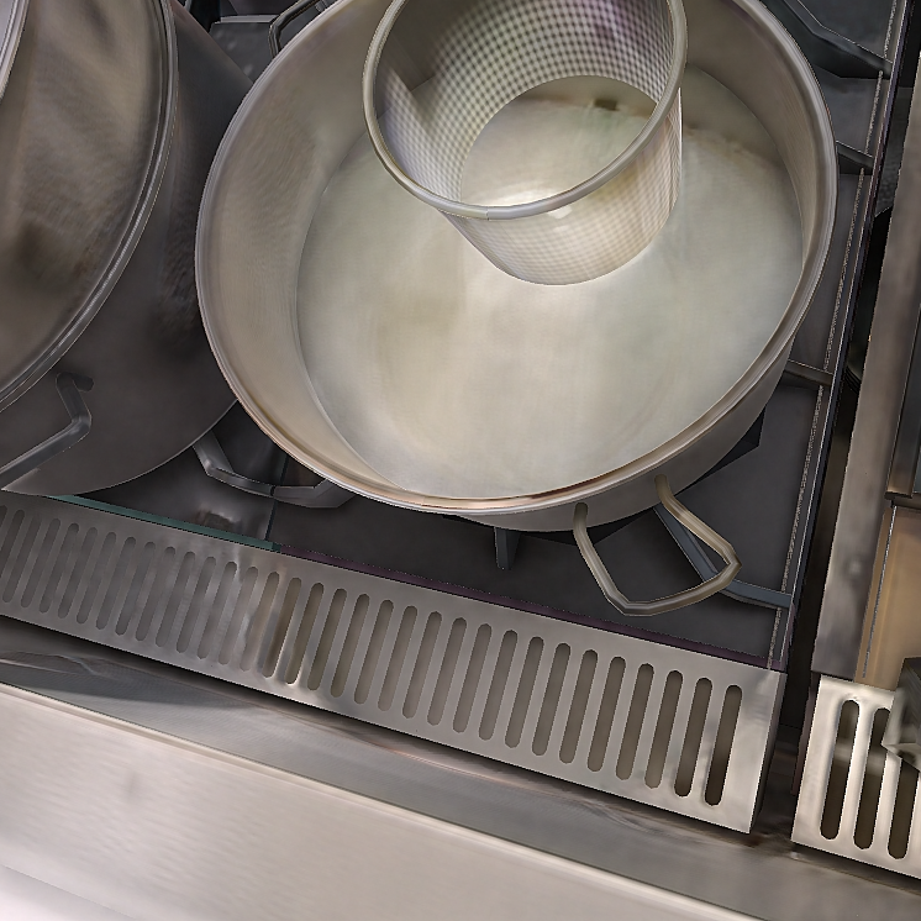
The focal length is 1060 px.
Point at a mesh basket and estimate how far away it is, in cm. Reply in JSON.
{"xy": [453, 56], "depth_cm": 51.9}
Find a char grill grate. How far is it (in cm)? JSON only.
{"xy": [919, 383], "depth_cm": 51.4}
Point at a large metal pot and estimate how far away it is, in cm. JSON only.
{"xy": [78, 433], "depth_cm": 47.1}
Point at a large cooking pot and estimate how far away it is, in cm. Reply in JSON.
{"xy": [724, 287], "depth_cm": 50.9}
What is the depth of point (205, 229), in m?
0.518
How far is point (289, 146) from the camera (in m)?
0.557
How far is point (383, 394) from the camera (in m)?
0.554
